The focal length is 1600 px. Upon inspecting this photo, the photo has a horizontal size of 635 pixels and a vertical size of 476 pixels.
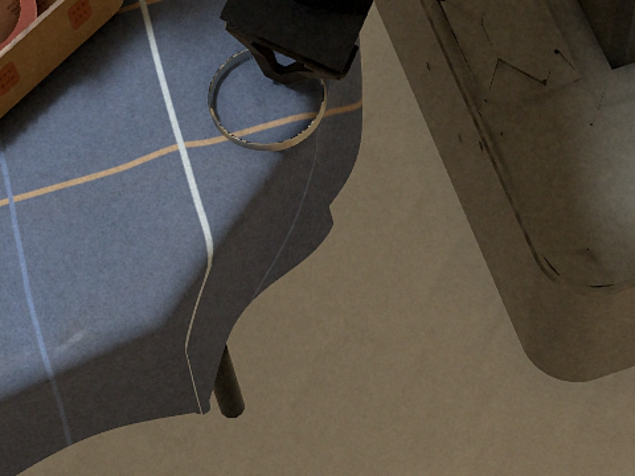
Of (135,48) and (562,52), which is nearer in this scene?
(135,48)

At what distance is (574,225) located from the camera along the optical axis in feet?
4.150

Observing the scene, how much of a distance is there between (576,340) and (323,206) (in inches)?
16.96

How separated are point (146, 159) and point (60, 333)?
10.9cm

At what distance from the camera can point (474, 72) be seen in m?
1.335

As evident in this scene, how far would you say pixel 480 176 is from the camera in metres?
1.358

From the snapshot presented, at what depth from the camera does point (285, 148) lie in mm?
869

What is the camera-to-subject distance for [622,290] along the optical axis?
1.239m

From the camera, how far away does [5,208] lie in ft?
2.838

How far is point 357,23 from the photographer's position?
0.788 m

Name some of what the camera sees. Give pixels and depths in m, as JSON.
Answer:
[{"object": "silver bangle", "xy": [220, 73], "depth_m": 0.887}]

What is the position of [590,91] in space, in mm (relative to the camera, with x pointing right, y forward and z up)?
(225, 1321, 121)

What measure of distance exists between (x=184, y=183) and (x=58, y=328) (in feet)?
0.339

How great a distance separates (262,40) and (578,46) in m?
0.592

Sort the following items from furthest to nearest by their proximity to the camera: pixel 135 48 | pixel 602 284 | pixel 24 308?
pixel 602 284
pixel 135 48
pixel 24 308

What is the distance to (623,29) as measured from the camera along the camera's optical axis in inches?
50.59

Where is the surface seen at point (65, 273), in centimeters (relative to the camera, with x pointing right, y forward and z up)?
(-13.2, 84.5, -1.8)

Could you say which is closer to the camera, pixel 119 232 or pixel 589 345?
pixel 119 232
